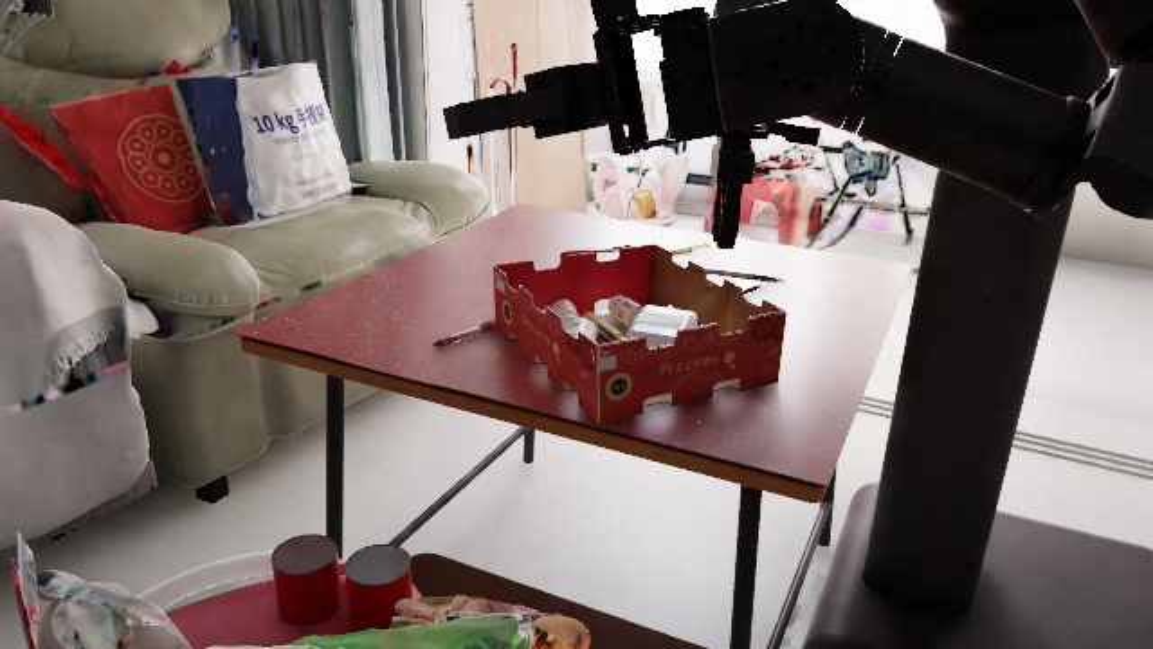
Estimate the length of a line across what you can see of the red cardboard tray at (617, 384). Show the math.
Real size ≈ 32.6 cm
Opposite edges: (521, 347), (787, 312)
Apparent size = √((787 - 521)² + (347 - 312)²) = 268 px
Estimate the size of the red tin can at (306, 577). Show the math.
Real size ≈ 9.5 cm
Opposite edges: (301, 535), (313, 625)
Apparent size = √((313 - 301)² + (625 - 535)²) = 91 px
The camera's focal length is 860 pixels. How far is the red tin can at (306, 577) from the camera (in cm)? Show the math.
Distance from the camera = focal length × real size / apparent size = 860 × 9.5 / 91 = 89.8 cm
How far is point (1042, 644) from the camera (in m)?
1.06
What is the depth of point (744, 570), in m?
0.99
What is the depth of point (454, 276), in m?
1.37
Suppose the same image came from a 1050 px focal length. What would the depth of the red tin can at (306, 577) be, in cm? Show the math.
Distance from the camera = focal length × real size / apparent size = 1050 × 9.5 / 91 = 109.6 cm
